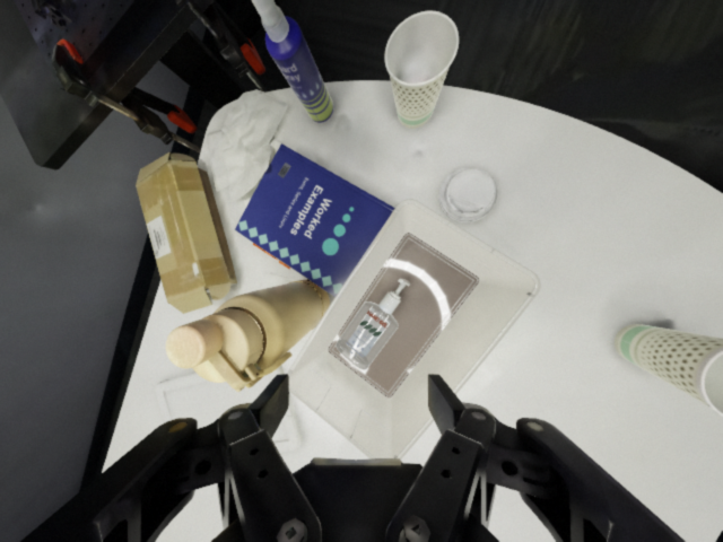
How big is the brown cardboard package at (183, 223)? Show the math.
Real size ≈ 30.5 cm
Edge pixels: (165, 154), (206, 306)
Apparent size = √((206 − 165)² + (306 − 154)²) = 157 px
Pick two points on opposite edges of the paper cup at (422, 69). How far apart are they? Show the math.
Real size ≈ 8.3 cm
Edge pixels: (384, 54), (444, 78)
Apparent size = √((444 − 384)² + (78 − 54)²) = 65 px
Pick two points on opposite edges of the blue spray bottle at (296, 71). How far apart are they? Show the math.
Real size ≈ 4.9 cm
Edge pixels: (284, 77), (315, 64)
Apparent size = √((315 − 284)² + (77 − 64)²) = 34 px
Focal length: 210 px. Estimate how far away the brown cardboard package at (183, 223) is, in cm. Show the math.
Depth = focal length × real size / apparent size = 210 × 30.5 / 157 = 40.8 cm
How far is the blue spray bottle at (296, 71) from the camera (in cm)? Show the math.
Depth = focal length × real size / apparent size = 210 × 4.9 / 34 = 30.3 cm
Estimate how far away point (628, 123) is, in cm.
89.4
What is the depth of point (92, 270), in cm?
112.4
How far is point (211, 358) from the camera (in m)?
0.184
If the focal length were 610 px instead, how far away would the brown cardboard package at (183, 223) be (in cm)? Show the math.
Depth = focal length × real size / apparent size = 610 × 30.5 / 157 = 118.5 cm
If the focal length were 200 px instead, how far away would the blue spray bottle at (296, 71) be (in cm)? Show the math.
Depth = focal length × real size / apparent size = 200 × 4.9 / 34 = 28.8 cm
